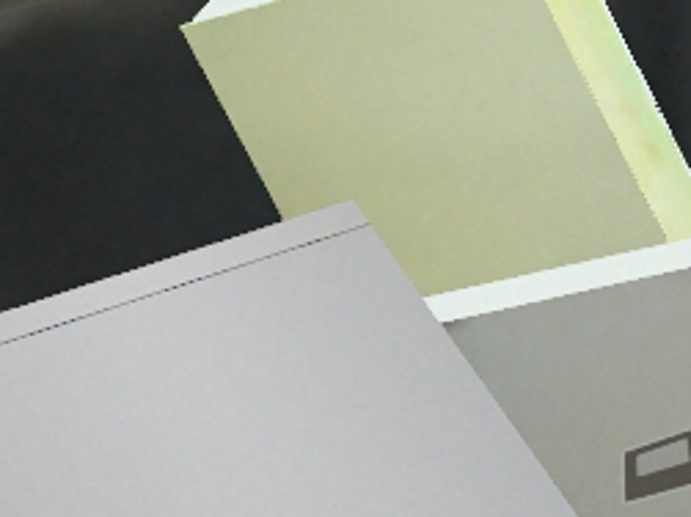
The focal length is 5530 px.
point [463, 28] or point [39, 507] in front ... point [39, 507]
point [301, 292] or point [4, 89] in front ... point [301, 292]
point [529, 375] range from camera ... 2.1 meters
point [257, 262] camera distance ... 2.1 meters
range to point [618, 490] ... 2.2 meters
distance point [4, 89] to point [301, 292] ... 1.2 meters
